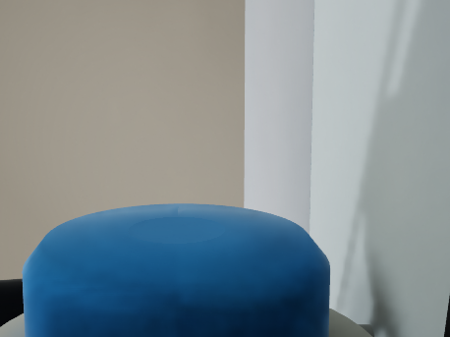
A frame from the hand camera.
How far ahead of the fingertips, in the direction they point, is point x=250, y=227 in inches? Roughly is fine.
1 inch
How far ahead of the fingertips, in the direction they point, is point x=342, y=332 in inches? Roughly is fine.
1 inch
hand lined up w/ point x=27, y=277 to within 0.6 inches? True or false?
false
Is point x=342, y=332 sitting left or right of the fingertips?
right
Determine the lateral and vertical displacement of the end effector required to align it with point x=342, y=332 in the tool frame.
1.2 inches right, 0.9 inches down
